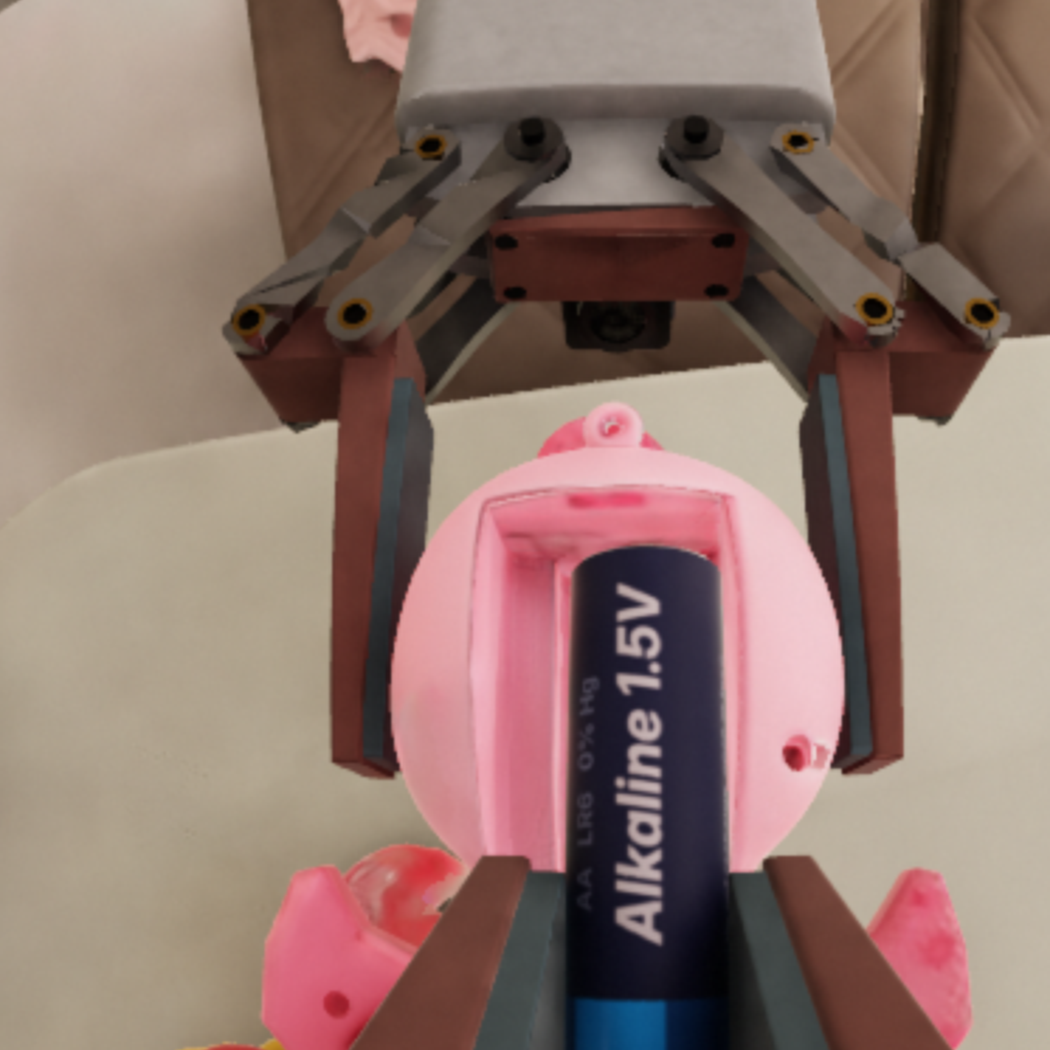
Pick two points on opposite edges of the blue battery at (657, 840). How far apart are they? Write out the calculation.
Real size ≈ 1.3 cm
Opposite edges: (565, 840), (728, 840)
Size in pixels = 728 − 565 = 163 px
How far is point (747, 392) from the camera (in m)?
0.420
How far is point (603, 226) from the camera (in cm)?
15.3
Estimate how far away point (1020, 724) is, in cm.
31.7
